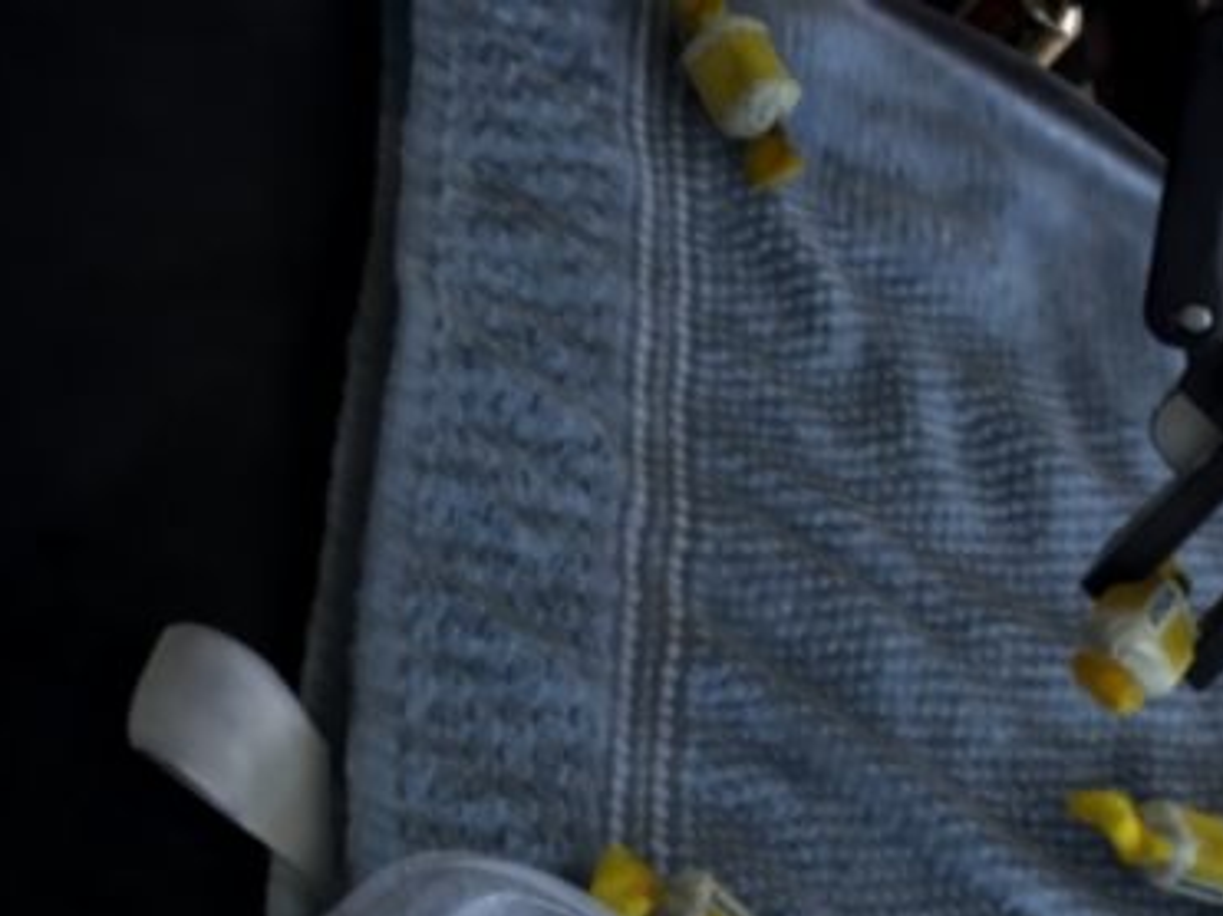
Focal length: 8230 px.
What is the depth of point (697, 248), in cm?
154.1
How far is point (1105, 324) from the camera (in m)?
1.626
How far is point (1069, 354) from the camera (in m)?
1.611
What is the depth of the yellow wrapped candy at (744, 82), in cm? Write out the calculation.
Actual size ~ 1.8 cm
Edges: (705, 104), (784, 60)
Size in pixels = sqrt((784 - 705)**2 + (104 - 60)**2) = 90 px
Depth = focal length * actual size / size in pixels = 8230 * 1.8 / 90 = 164.6 cm
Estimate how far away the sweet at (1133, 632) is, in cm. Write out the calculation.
Actual size ~ 2.0 cm
Edges: (1109, 589), (1167, 691)
Size in pixels = sqrt((1167 - 1109)**2 + (691 - 589)**2) = 117 px
Depth = focal length * actual size / size in pixels = 8230 * 2.0 / 117 = 140.7 cm
